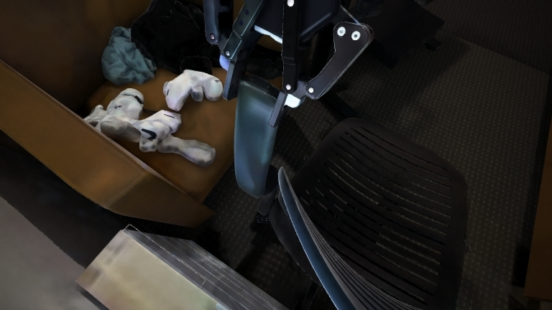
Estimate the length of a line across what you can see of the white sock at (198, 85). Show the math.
True span ≈ 17.2 cm
Endpoints: (165, 95), (219, 79)
Span in the image = √((219 − 165)² + (95 − 79)²) = 56 px
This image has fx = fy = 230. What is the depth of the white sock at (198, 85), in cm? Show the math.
Distance from the camera = focal length × true span ÷ span in the image = 230 × 17.2 ÷ 56 = 70.6 cm
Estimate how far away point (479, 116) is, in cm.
131.5
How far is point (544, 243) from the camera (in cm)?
91.3
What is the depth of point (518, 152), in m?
1.230
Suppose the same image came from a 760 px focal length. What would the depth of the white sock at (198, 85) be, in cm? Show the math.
Distance from the camera = focal length × true span ÷ span in the image = 760 × 17.2 ÷ 56 = 233.4 cm
